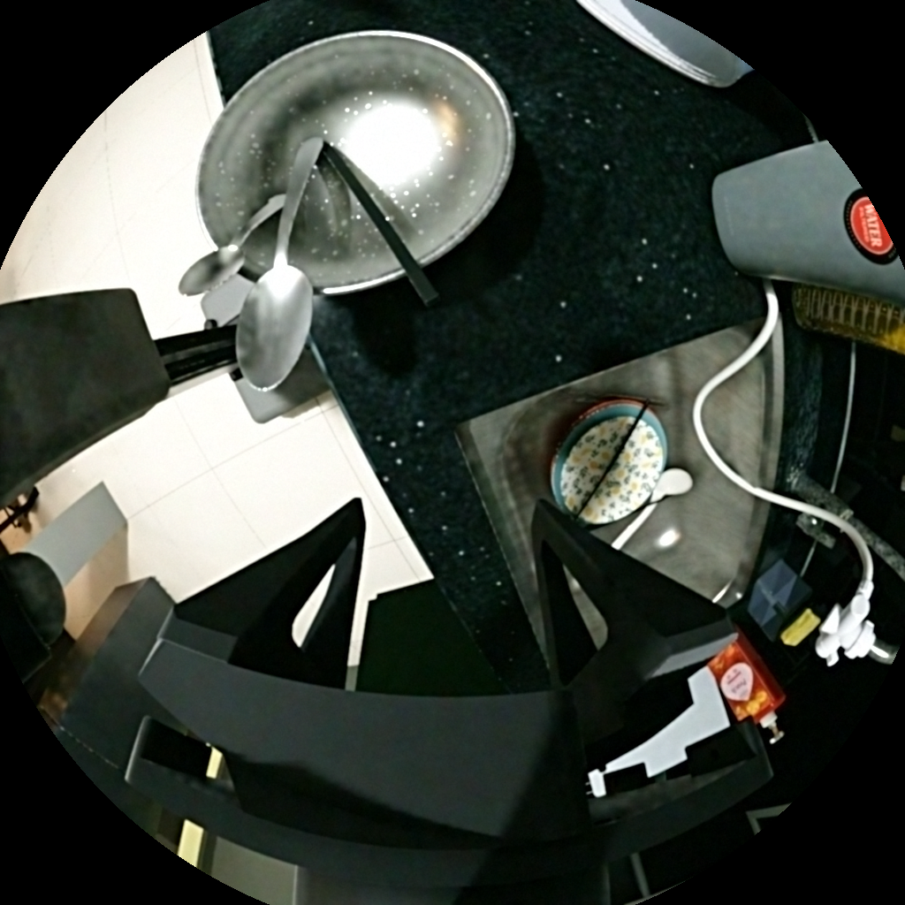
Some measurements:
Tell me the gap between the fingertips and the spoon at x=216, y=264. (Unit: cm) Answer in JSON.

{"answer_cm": 17}

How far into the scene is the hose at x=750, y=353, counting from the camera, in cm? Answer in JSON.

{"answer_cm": 26}

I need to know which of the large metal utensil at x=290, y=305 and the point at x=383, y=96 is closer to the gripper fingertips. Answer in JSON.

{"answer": "large metal utensil at x=290, y=305"}

